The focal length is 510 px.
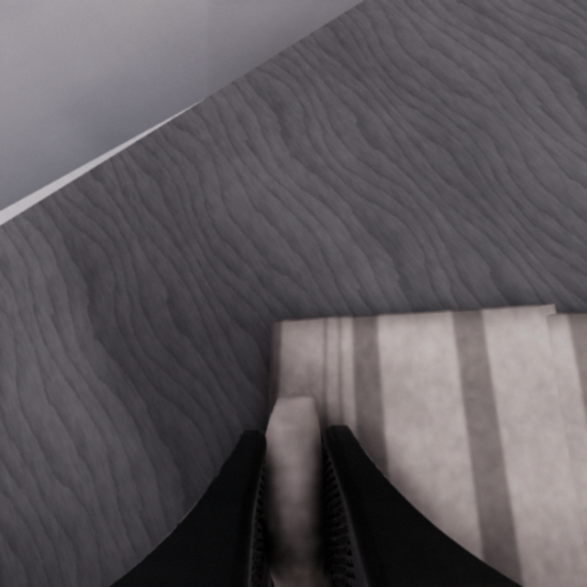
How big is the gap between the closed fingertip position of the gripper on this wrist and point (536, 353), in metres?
0.07

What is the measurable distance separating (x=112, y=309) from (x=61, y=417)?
33mm

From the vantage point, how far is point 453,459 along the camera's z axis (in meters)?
0.12

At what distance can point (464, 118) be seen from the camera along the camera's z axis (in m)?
0.16

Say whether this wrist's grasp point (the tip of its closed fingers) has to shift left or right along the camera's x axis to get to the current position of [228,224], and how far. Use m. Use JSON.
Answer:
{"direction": "left", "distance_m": 0.020}

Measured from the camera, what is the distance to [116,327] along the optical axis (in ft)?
0.49

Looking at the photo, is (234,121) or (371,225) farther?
(234,121)

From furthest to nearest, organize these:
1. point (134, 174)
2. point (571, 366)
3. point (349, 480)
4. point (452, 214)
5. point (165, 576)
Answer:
point (134, 174) > point (452, 214) > point (571, 366) > point (349, 480) > point (165, 576)

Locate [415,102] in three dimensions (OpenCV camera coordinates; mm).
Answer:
(39, -61, 165)

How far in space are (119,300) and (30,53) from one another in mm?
250

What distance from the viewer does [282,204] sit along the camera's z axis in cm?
15.8

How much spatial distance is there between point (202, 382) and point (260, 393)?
0.66 inches

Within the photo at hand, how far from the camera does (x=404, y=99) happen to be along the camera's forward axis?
16.6 centimetres

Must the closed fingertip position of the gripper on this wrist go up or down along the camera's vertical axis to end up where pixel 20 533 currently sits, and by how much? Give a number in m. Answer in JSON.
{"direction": "down", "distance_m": 0.022}

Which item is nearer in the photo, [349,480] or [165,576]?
[165,576]

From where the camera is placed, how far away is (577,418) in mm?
121

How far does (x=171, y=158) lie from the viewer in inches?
6.70

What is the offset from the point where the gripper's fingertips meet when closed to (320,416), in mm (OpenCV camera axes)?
(6, -9, 5)

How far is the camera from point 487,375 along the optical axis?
0.416 ft

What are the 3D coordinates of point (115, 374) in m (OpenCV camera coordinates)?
(-0.051, 0.023, 0.146)

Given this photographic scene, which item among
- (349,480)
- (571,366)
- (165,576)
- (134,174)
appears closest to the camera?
(165,576)

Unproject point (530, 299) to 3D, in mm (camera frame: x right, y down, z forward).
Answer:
(63, 2, 137)

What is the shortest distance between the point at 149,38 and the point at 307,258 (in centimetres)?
28.1

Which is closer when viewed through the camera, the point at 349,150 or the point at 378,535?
the point at 378,535

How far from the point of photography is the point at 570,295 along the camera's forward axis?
136 mm

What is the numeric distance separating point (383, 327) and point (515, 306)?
0.113ft

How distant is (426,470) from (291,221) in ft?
0.26
